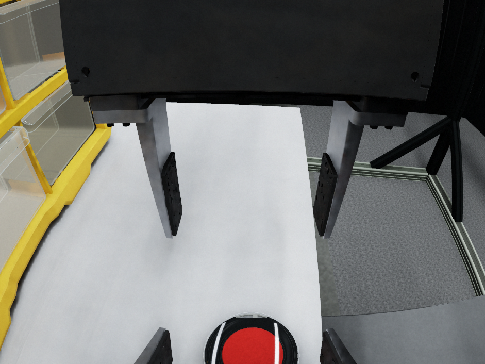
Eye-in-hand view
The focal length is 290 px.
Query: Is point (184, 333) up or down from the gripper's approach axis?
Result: down
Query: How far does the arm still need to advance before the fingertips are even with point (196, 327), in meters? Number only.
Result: 0.035
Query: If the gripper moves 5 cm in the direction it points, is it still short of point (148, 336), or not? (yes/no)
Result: No
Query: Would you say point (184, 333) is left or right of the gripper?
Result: left
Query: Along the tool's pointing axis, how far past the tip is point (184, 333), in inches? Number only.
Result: 1.2
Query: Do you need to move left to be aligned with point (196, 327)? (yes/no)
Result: Yes
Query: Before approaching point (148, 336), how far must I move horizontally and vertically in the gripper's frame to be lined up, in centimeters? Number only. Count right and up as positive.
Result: [-6.8, -1.4]
